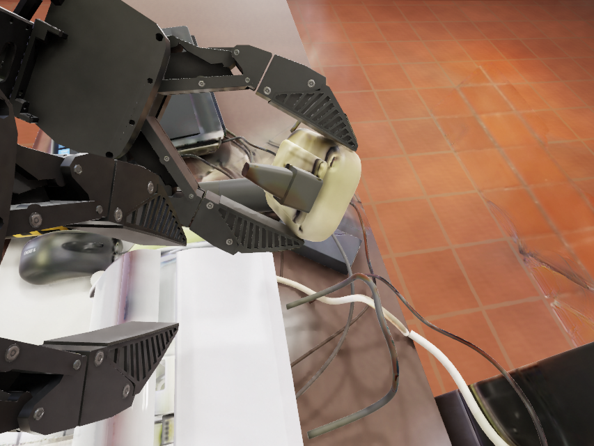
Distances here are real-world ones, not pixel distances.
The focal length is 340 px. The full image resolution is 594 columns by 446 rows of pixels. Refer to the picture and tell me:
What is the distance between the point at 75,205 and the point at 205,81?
120 mm

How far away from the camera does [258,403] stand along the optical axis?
0.815 ft

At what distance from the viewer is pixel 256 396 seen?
25.1cm

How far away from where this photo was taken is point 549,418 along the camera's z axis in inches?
10.96

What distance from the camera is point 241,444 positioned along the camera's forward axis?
0.232 metres

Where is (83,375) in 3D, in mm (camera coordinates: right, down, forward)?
(-72, 51, 116)

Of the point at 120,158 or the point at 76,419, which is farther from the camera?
the point at 120,158

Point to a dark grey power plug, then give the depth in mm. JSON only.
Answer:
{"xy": [297, 186], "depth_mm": 210}

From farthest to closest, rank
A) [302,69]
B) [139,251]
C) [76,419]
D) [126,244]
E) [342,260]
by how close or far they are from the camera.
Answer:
1. [126,244]
2. [342,260]
3. [139,251]
4. [302,69]
5. [76,419]

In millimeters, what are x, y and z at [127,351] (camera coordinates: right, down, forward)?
(-70, 53, 142)

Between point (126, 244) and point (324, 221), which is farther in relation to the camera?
point (126, 244)

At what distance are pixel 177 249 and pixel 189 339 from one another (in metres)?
0.087

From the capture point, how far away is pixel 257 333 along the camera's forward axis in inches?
10.92

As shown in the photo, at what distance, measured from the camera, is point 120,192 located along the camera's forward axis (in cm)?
13.5

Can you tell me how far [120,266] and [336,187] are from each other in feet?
0.662

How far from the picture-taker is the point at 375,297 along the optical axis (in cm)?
32.2

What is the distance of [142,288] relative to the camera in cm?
27.8

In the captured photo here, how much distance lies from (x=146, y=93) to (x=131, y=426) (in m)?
0.209
